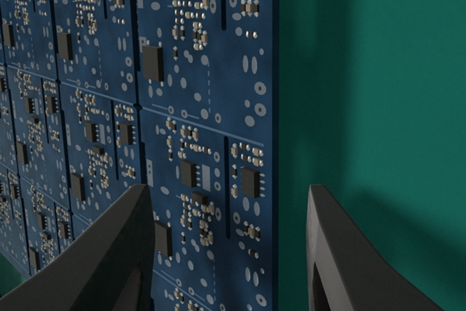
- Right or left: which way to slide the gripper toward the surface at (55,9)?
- Left
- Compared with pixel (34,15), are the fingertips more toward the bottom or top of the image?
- Bottom
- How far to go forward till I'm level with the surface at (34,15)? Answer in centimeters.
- 8.7 cm
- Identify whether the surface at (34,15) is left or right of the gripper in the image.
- Left
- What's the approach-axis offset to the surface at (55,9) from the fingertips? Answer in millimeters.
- 75 mm
